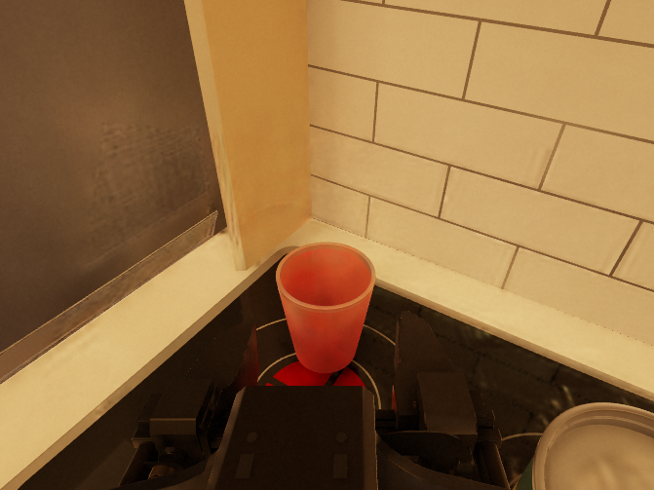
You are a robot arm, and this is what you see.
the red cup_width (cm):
3.9
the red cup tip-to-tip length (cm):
6.1
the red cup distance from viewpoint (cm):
17.5
